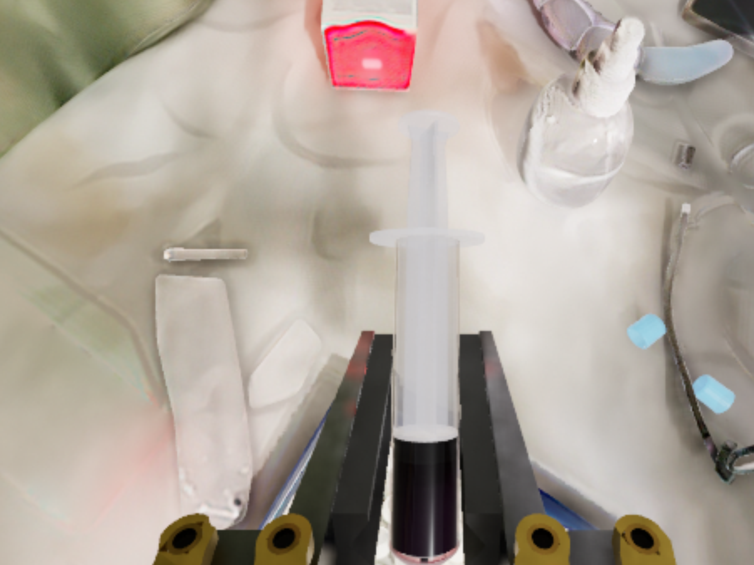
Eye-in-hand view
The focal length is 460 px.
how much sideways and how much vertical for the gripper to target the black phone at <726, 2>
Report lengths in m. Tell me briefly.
Translate 0.232 metres right and 0.135 metres up.
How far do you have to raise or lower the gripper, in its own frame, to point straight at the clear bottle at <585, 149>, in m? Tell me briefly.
I'd say 0.050 metres up.
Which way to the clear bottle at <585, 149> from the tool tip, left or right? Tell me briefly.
Easy: right.
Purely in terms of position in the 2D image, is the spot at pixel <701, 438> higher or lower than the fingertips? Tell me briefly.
The spot at pixel <701, 438> is lower in the 2D image.
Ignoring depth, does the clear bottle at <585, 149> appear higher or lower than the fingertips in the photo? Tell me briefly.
In the photo, the clear bottle at <585, 149> appears higher than the fingertips.
